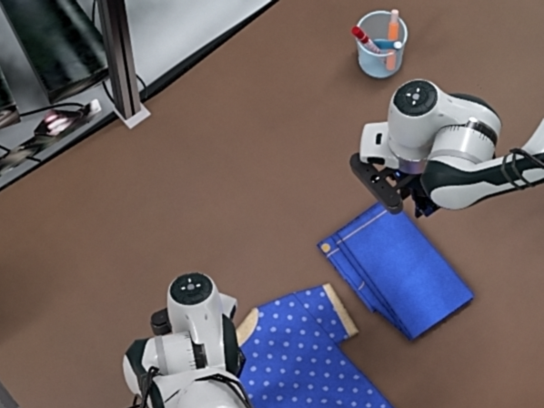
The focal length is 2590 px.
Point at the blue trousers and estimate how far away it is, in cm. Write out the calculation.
Pixel: (391, 280)
Opposite edges: (353, 219), (438, 321)
Apparent size = √((438 − 353)² + (321 − 219)²) = 133 px
Real size ≈ 24.4 cm
Depth = focal length × real size / apparent size = 2590 × 24.4 / 133 = 475.2 cm
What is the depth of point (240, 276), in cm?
461.3
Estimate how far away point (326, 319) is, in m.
4.566
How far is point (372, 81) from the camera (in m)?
4.759
